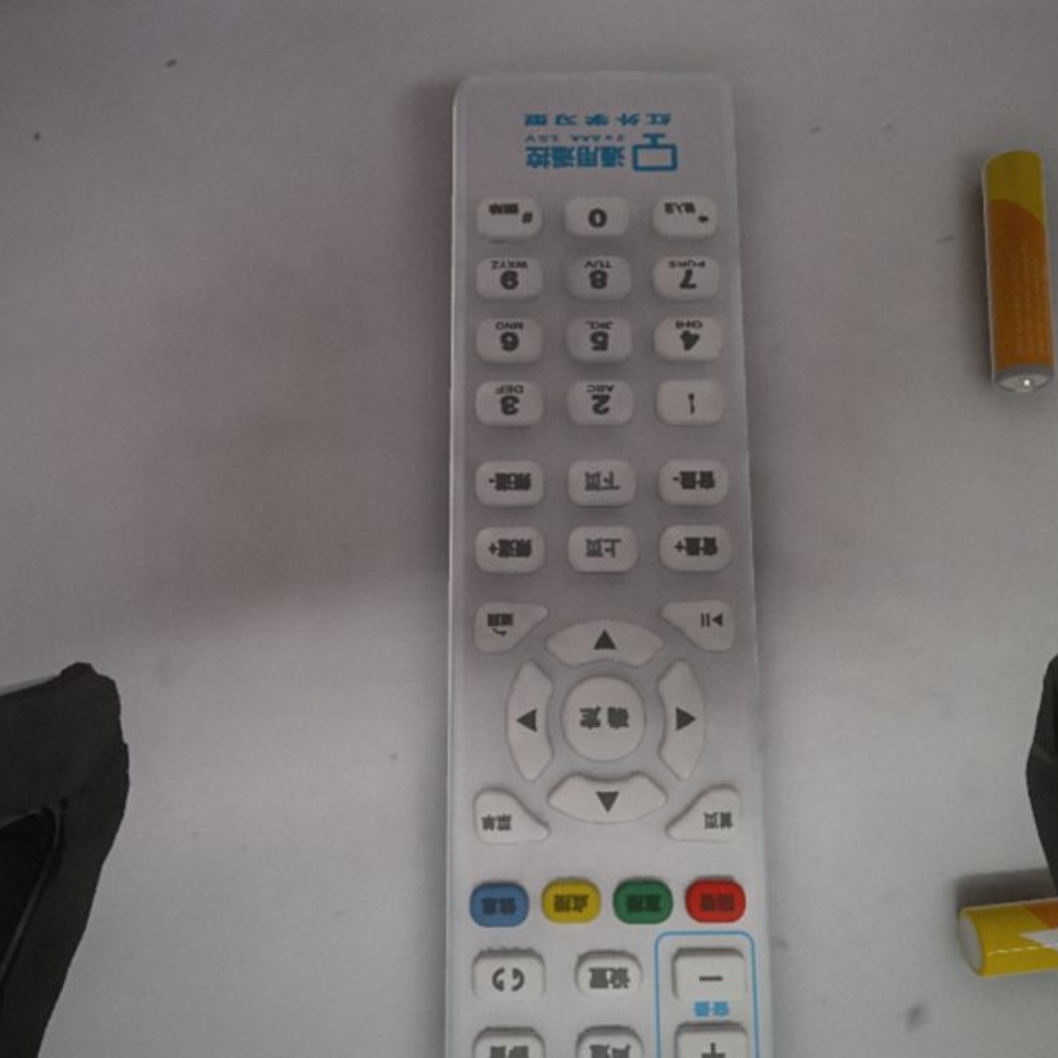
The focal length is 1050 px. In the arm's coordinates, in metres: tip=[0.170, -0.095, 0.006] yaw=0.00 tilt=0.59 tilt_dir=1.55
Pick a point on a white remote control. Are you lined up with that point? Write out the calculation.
White remote control: pixel (552, 658)
Spot straight below the gripper: (565, 748)
Gap right in the image ≈ -0.002 m
Gap up in the image ≈ 0.013 m
Image right, in the arm's axes = (cos(yaw), sin(yaw)) = (cos(0.00), sin(0.00)) = (1.000, 0.000)
Image up, in the arm's axes = (-sin(yaw), cos(yaw)) = (0.000, 1.000)
Move = gap right × image right + gap up × image up = -0.002 × (1.000, 0.000) + 0.013 × (0.000, 1.000) = (-0.002, 0.013) m
New position = tip + move = (0.170, -0.095) + (-0.002, 0.013) = (0.168, -0.082) m
Length of the move = √((-0.002)² + 0.013²) = 0.013 m
Lined up (within 0.02 m)? 0.013 < 0.02, so yes
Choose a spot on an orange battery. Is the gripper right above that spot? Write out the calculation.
Orange battery: pixel (1019, 242)
Spot straight below the gripper: (565, 748)
Gap right in the image ≈ 0.081 m
Gap up in the image ≈ 0.088 m
Image right, in the arm's axes = (cos(yaw), sin(yaw)) = (cos(0.00), sin(0.00)) = (1.000, 0.000)
Image up, in the arm's axes = (-sin(yaw), cos(yaw)) = (0.000, 1.000)
Move = gap right × image right + gap up × image up = 0.081 × (1.000, 0.000) + 0.088 × (0.000, 1.000) = (0.081, 0.088) m
New position = tip + move = (0.170, -0.095) + (0.081, 0.088) = (0.251, -0.007) m
Length of the move = √(0.081² + 0.088²) = 0.120 m
Lined up (within 0.02 m)? 0.120 ≥ 0.02, so no
